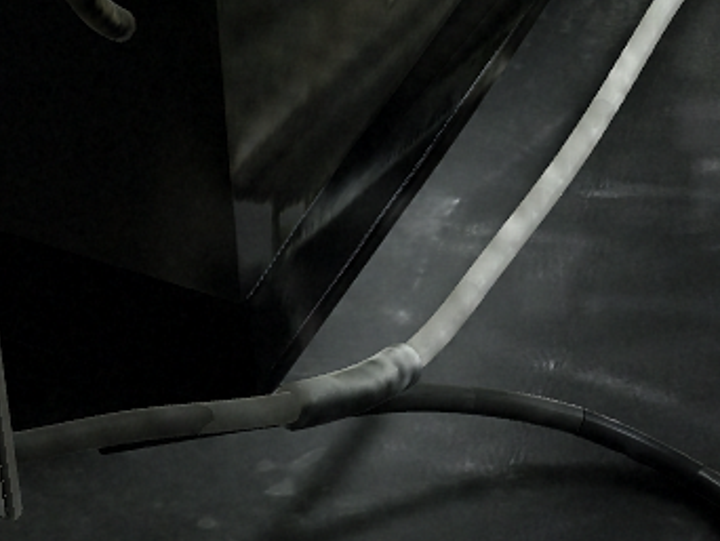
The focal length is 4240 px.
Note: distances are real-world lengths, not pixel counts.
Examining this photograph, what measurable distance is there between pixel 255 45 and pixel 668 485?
0.559 feet

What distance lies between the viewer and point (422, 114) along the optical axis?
125.4 centimetres

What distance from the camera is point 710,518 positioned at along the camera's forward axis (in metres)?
1.162

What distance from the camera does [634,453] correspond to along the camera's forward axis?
1.168 m

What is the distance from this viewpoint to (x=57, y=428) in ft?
3.398

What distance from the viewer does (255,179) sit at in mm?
1154

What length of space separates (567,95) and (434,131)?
5.3cm

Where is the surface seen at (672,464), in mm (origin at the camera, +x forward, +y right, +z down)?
(1166, 86, 53)

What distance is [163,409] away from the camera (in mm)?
1056

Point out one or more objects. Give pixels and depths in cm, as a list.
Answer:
- white power cord (401, 363): 111.3 cm

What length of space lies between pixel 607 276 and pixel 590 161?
5.2 centimetres

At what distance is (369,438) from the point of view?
1.191 m

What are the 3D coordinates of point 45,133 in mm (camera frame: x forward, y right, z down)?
(1160, -86, -37)

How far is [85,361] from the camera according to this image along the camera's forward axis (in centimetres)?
121.4
